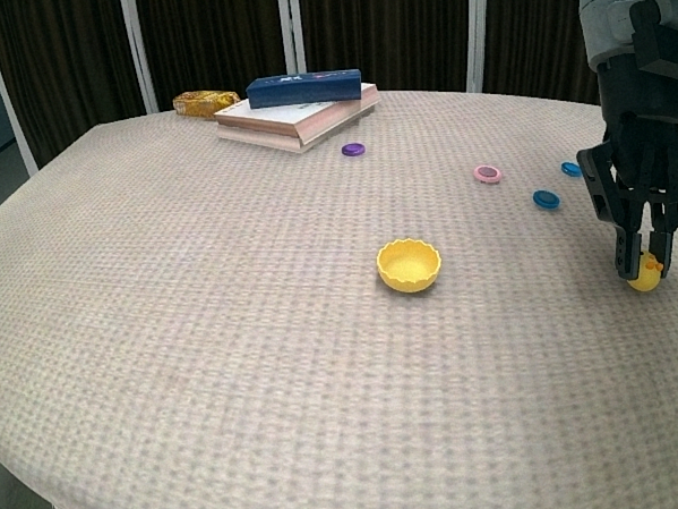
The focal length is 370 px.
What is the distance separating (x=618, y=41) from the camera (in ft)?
0.595

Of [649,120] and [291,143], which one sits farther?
[291,143]

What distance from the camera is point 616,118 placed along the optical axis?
20.9 centimetres

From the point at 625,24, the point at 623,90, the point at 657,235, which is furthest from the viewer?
the point at 657,235

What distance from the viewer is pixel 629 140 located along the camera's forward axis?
207 mm

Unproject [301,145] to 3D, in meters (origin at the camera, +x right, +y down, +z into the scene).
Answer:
(-0.047, -0.138, 0.454)

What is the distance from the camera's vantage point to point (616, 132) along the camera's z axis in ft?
0.688

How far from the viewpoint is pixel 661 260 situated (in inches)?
8.64

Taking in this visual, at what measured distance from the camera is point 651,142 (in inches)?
8.03

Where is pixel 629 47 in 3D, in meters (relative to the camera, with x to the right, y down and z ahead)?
(0.209, -0.148, 0.177)

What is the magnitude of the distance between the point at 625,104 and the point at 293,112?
0.392 metres

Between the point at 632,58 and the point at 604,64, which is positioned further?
the point at 604,64

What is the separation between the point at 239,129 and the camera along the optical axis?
0.503m

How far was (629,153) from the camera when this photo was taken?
20.9 centimetres

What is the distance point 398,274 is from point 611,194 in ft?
0.572

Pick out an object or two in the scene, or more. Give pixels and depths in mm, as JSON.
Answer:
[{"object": "yellow container", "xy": [413, 270], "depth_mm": 279}, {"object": "small yellow toy chick", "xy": [652, 279], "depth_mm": 216}, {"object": "dark blue long box", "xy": [264, 94], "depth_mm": 487}, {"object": "flat rectangular block", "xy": [303, 128], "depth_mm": 448}]

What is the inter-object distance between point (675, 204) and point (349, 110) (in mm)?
431
